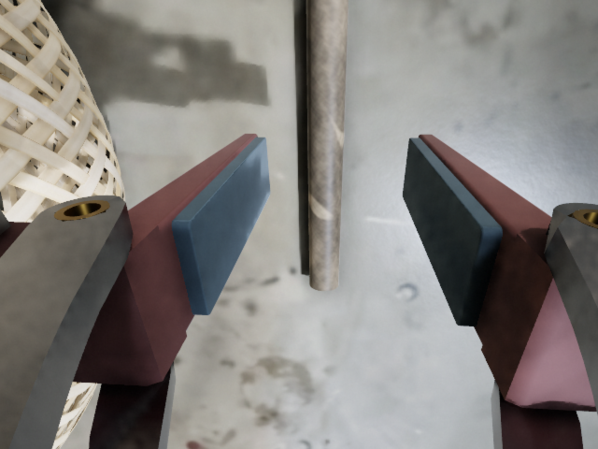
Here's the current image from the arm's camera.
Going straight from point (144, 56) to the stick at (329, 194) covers 5.5 inches.
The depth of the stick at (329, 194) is 8.0 inches.
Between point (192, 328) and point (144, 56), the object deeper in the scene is point (192, 328).
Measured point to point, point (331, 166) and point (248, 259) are 3.7 inches apart.
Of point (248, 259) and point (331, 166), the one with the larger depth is point (248, 259).
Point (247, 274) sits 9.7 inches from the camera.
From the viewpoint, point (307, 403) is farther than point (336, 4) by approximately 4.2 inches.
